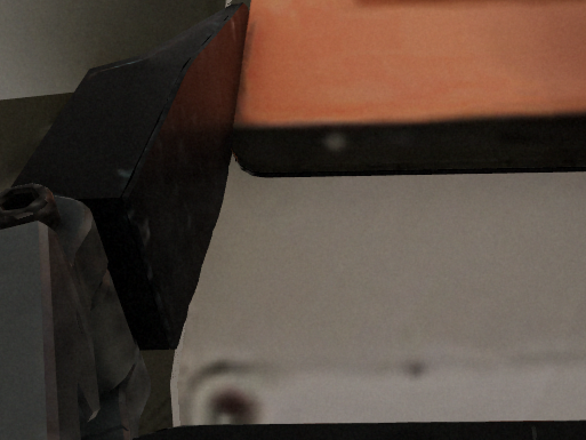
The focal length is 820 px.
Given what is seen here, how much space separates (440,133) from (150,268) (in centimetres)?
4.7

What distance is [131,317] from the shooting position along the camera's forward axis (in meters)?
0.088

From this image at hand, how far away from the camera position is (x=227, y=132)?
115 millimetres

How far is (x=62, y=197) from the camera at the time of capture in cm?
7.8

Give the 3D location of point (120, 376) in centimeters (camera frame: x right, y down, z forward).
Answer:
(-1.6, 1.5, 8.0)

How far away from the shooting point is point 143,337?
0.090 meters

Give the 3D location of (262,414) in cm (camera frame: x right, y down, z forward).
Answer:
(-0.4, 2.7, 11.7)

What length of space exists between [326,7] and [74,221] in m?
0.067

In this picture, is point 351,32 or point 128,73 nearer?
point 128,73

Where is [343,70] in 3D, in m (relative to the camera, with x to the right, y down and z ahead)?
(0.007, -0.022, 0.120)

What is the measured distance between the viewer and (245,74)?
123 mm

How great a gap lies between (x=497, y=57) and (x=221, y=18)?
4.0cm

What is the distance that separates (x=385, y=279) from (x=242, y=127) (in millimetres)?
30

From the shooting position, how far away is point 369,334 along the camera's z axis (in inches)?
4.59

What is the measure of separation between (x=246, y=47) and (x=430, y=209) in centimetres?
3.7

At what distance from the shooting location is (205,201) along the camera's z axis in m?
0.103

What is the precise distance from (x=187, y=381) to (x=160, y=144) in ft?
0.141

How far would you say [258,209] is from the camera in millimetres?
130

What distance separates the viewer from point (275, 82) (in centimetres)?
12.1
